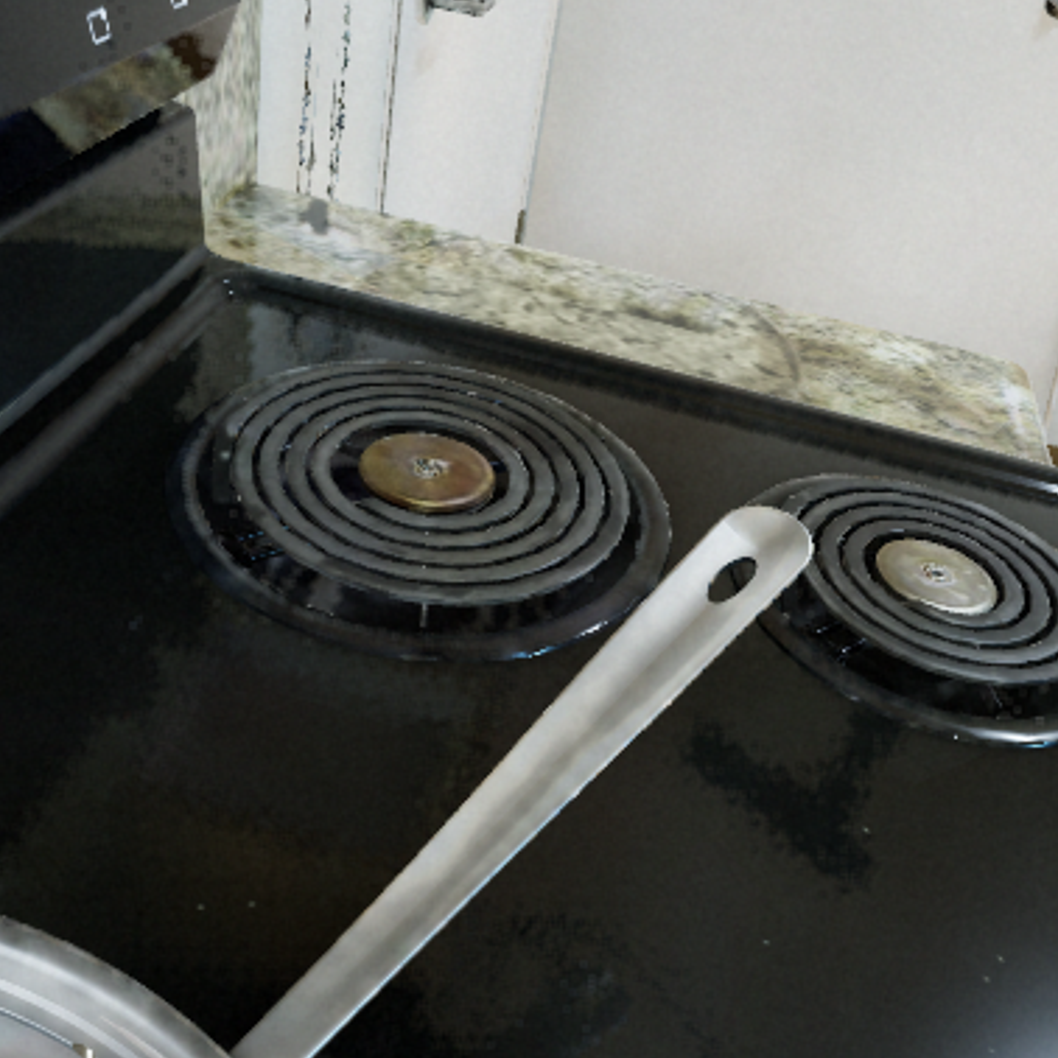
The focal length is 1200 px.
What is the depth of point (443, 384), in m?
0.614
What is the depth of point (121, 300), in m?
0.621
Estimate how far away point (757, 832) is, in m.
0.424
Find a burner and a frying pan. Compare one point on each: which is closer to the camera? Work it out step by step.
Burner: at (398, 477), depth ≈ 54.3 cm
Frying pan: at (538, 787), depth ≈ 31.2 cm
Depths: 31.2 < 54.3
Answer: frying pan
